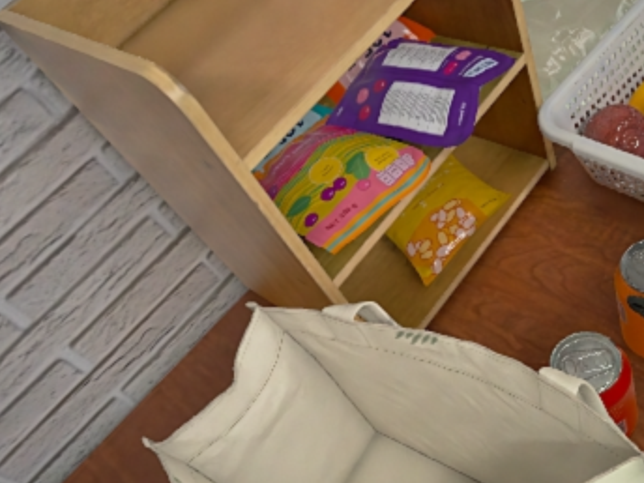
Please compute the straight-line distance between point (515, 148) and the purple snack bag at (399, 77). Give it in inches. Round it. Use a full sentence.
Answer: The segment joining point (515, 148) and the purple snack bag at (399, 77) has a length of 8 in.
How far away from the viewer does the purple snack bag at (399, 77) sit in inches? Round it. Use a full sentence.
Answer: Seen from the camera, the purple snack bag at (399, 77) lies at a depth of 25 in.
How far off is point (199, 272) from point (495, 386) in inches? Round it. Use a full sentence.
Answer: In the real scene, point (495, 386) and point (199, 272) are separated by 20 in, point to point.
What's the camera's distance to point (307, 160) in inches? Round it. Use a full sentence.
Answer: The distance from the camera to point (307, 160) comes out to 24 in.
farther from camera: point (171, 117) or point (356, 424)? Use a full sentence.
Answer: Between point (171, 117) and point (356, 424), the one lying at greater depth is point (356, 424).
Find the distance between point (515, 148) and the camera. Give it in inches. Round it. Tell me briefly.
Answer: Point (515, 148) has a depth from the camera of 30 in.
